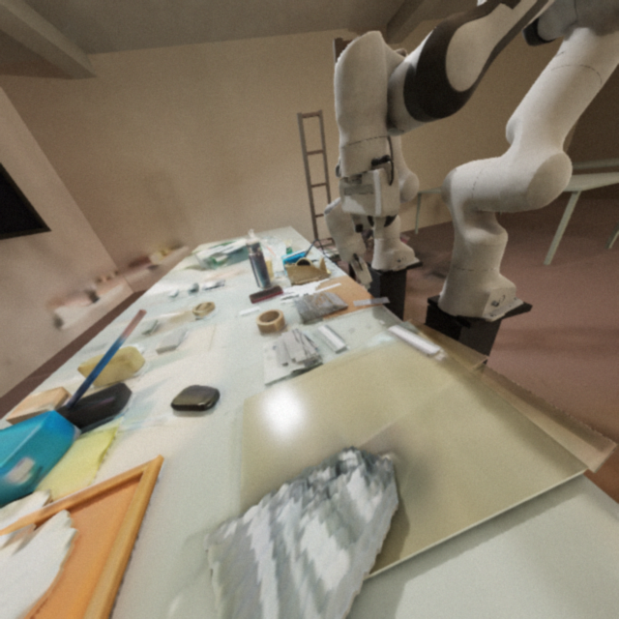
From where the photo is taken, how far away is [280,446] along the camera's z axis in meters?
0.387

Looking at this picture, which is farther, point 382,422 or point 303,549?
point 382,422

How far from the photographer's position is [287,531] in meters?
0.277

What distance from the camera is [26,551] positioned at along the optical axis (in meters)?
0.312

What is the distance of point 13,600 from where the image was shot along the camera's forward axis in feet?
0.898

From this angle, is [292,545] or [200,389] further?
[200,389]

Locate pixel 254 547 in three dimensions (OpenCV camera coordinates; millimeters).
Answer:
(-69, 302, 267)

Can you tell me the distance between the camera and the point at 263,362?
60.3cm

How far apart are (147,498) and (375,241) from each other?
1.074 m

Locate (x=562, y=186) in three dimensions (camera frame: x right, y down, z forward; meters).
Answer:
(0.471, -0.230, 0.392)

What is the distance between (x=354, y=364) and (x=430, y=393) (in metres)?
0.171

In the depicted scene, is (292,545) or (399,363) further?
(399,363)

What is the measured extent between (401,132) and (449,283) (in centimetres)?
42.1

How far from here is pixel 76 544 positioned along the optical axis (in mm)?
319

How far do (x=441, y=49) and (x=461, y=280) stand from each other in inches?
18.90

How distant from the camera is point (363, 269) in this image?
64.2cm

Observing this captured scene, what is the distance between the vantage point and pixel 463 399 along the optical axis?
406 millimetres
